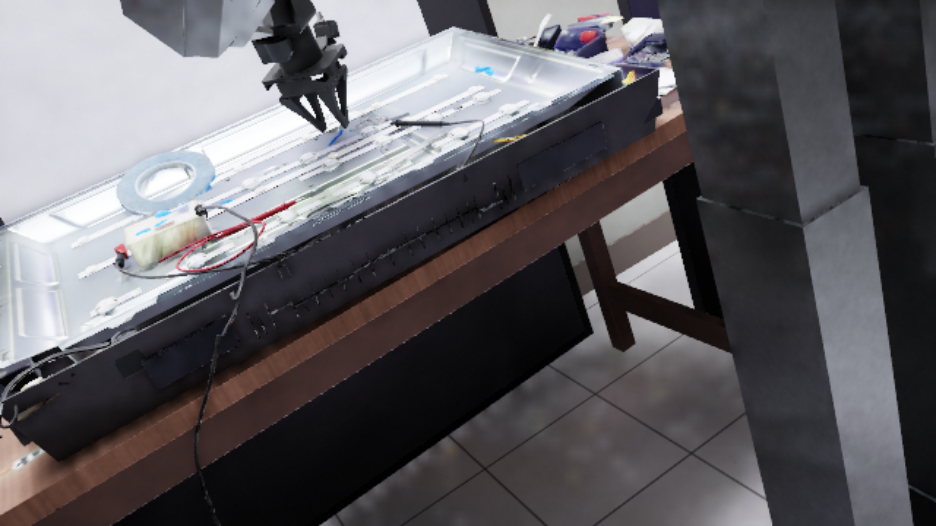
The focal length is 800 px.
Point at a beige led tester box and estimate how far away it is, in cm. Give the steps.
Position in the image: (186, 228)
Endpoints: (117, 254), (207, 218)
Size in pixels = √((207 - 117)² + (254 - 218)²) = 97 px
Actual size ≈ 11.5 cm
Distance = focal length · actual size / size in pixels = 800 · 11.5 / 97 = 94.8 cm
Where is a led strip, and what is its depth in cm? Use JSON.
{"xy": [372, 130], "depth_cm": 106.7}
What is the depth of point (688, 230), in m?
1.646
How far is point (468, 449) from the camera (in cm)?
172.4
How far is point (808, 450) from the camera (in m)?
0.473
